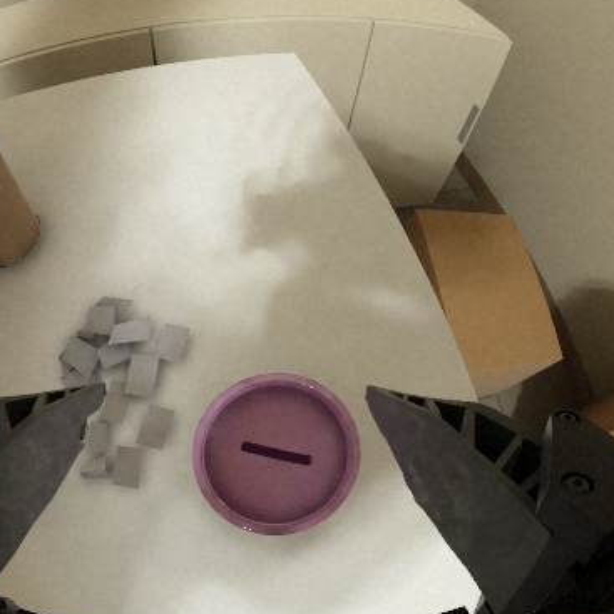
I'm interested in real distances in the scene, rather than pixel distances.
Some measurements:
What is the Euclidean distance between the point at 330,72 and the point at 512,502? 0.889 m
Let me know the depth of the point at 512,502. 0.056 m
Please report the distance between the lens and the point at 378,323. 0.315 m
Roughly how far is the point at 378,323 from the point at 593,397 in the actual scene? 1.300 m
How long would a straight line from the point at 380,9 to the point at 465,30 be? 0.235 m
